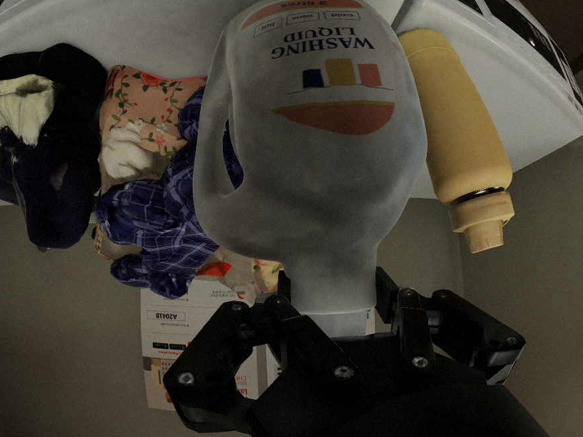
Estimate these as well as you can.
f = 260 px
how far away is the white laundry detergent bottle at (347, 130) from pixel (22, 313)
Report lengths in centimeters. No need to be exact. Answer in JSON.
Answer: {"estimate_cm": 137}
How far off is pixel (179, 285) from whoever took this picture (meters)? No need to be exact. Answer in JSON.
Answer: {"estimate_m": 0.44}
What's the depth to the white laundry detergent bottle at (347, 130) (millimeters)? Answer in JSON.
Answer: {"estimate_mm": 130}
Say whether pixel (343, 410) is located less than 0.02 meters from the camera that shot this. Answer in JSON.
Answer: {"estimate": false}
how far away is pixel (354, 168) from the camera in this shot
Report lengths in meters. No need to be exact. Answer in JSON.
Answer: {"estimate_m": 0.13}
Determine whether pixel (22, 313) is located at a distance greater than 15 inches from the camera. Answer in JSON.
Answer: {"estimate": true}
